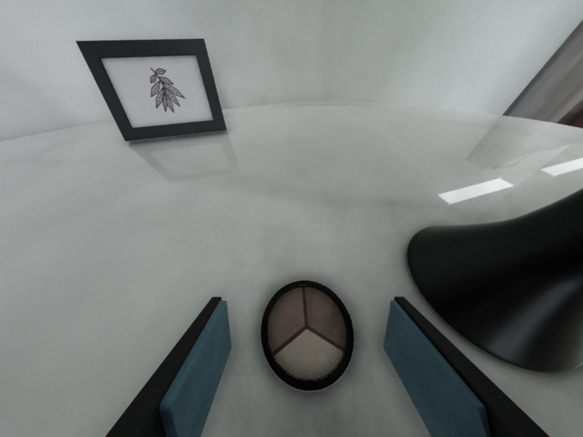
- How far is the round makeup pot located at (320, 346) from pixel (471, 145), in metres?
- 0.366 metres.
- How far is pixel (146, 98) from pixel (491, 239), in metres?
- 0.419 metres.
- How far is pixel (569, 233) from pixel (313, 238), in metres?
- 0.130 metres.
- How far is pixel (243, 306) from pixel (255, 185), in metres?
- 0.132 metres.
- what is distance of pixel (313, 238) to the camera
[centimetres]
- 15.2 centimetres.
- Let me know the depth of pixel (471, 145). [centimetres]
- 26.4 centimetres.
